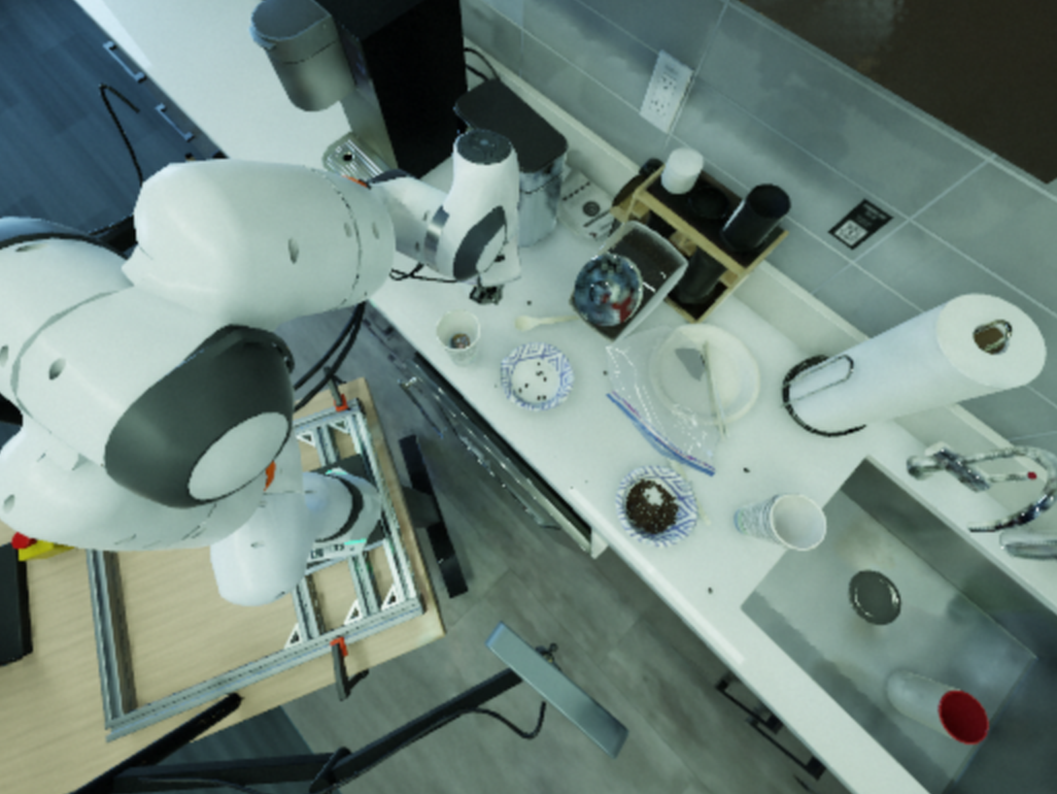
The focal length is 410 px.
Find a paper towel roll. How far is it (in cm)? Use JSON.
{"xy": [952, 368], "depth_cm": 53.0}
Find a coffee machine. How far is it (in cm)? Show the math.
Location: (332, 27)
Edge pixels: (306, 111), (461, 16)
Apparent span = √((461 - 306)² + (111 - 16)²) = 182 px
Real span ≈ 35.5 cm
Depth = focal length · real span / apparent span = 410 · 35.5 / 182 = 80.0 cm
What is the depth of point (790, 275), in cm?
80.8
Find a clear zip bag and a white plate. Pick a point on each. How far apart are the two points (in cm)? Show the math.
Clear zip bag: pixel (680, 417), depth ≈ 80.4 cm
White plate: pixel (734, 374), depth ≈ 87.1 cm
Offset in the image plane ≈ 17.1 cm
Depth offset = 87.1 - 80.4 = 6.7 cm
Distance = √(offset in the image plane² + depth offset²) = √(17.1² + 6.7²) = 18.4 cm
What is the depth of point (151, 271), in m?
0.243
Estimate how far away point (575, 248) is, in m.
0.964
